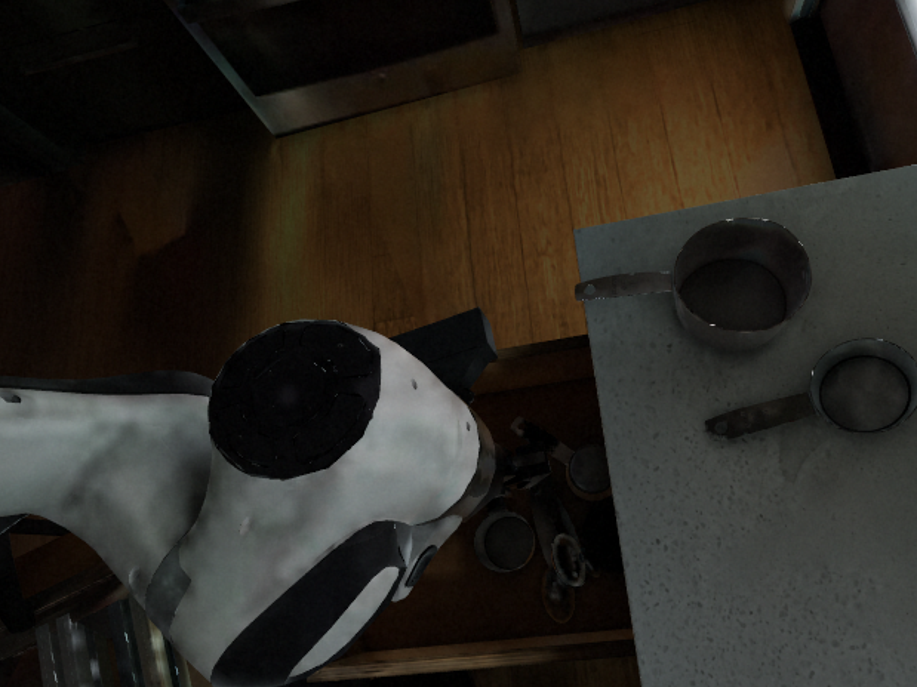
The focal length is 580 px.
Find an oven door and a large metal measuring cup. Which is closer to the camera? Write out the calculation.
Oven door: at (279, 11), depth: about 132.3 cm
Large metal measuring cup: at (759, 286), depth: about 43.1 cm
Comparison: 43.1 < 132.3
Answer: large metal measuring cup
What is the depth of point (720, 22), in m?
1.571
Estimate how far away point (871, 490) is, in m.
0.383
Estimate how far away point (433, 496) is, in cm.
30.8
